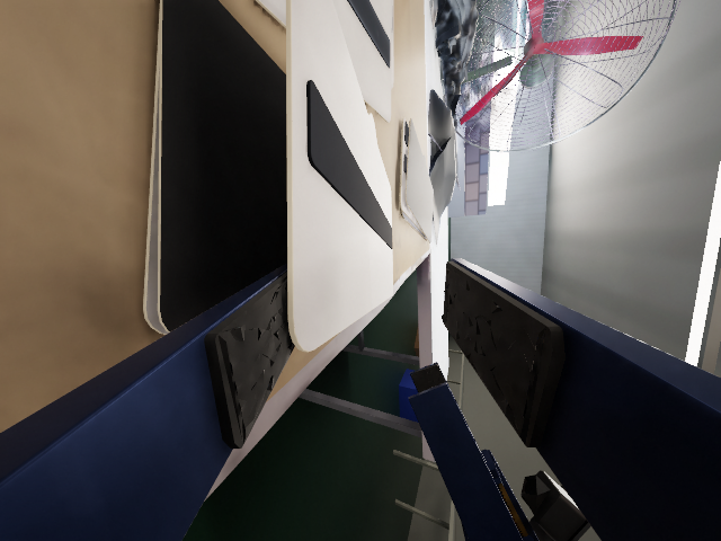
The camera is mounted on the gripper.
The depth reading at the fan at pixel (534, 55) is 992 mm.
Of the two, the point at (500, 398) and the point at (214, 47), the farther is the point at (214, 47).
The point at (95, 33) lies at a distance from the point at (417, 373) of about 255 mm.
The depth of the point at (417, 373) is 203 mm.
